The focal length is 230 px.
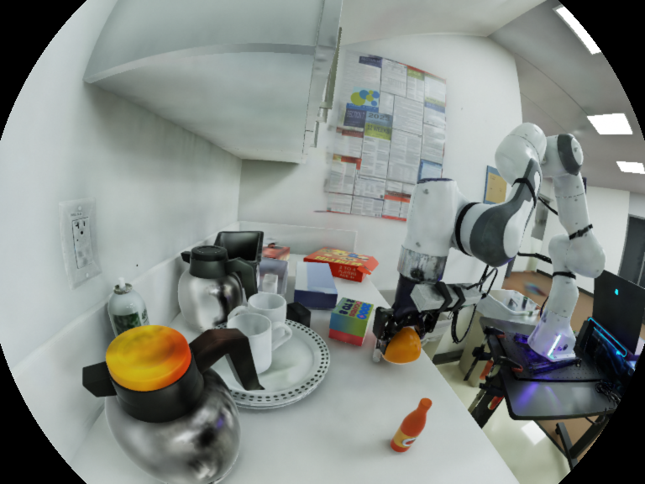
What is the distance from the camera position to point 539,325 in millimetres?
495

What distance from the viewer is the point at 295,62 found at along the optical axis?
199 mm

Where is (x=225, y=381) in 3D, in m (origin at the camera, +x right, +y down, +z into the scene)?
(-0.164, 0.235, 0.321)

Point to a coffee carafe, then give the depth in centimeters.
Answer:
(157, 439), 11.2 centimeters

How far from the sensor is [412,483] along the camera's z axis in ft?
0.554

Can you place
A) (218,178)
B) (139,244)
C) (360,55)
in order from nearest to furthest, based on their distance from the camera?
(139,244)
(218,178)
(360,55)

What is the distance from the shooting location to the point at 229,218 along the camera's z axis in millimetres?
1024

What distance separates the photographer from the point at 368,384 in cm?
37.8

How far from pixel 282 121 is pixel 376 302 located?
2.006 ft

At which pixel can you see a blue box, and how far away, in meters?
[318, 290], 0.651 meters

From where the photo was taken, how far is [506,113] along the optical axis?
46.12 inches

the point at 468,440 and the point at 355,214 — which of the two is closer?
the point at 468,440

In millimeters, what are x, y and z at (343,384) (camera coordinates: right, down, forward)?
(38, 264, 375)

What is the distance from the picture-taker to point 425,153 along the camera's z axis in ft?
3.902

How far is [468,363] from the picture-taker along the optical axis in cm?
139.2

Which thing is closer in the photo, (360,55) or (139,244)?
(139,244)

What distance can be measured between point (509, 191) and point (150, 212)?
6.514 feet

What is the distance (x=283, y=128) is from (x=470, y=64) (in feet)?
5.342

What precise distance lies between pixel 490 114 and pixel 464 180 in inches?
22.90

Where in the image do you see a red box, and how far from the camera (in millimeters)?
(337, 259), 1011 millimeters
